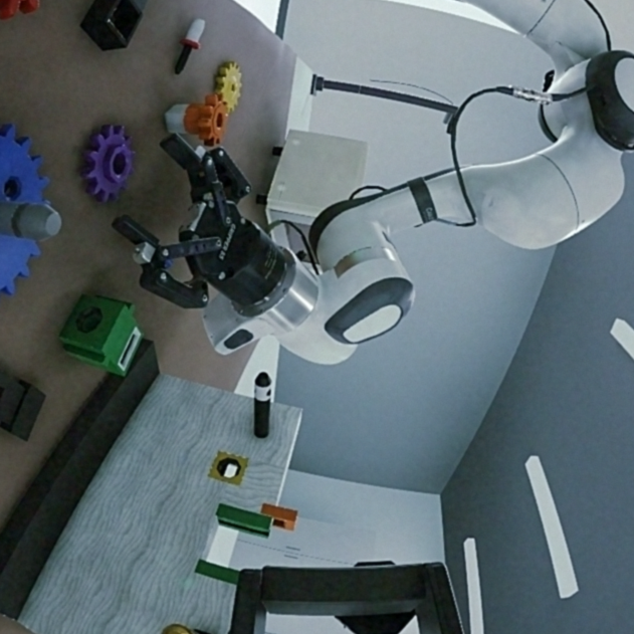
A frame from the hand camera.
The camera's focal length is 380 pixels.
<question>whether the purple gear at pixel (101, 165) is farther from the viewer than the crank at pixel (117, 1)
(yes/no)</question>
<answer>Yes</answer>
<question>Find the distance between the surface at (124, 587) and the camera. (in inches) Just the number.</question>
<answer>8.9</answer>
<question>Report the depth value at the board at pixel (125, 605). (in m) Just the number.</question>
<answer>0.214</answer>
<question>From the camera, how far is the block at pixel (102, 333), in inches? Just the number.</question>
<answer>10.5</answer>
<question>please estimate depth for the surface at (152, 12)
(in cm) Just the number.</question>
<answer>24.9</answer>
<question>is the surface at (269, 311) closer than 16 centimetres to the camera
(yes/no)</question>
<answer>No</answer>
